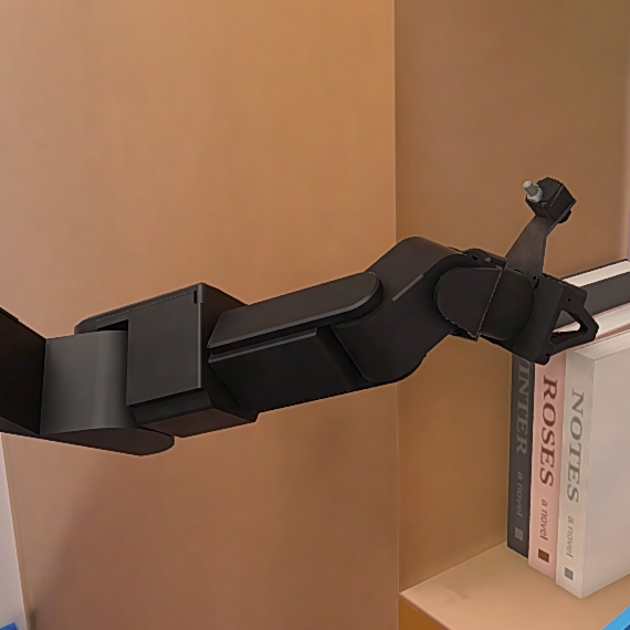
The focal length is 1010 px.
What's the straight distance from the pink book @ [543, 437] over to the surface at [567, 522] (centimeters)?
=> 7.9 cm
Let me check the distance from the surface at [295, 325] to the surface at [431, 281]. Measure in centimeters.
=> 10.5 cm
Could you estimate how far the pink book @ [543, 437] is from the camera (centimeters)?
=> 92.6 cm
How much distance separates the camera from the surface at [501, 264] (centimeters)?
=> 77.6 cm
